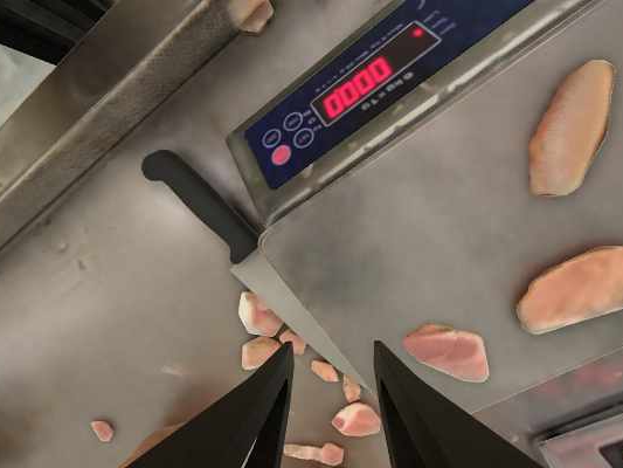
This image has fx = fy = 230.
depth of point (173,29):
16.5 cm
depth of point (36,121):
19.1 cm
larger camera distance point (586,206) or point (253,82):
point (253,82)
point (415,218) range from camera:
11.9 cm
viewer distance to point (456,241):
12.0 cm
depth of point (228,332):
28.0 cm
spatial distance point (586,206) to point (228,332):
32.1 cm
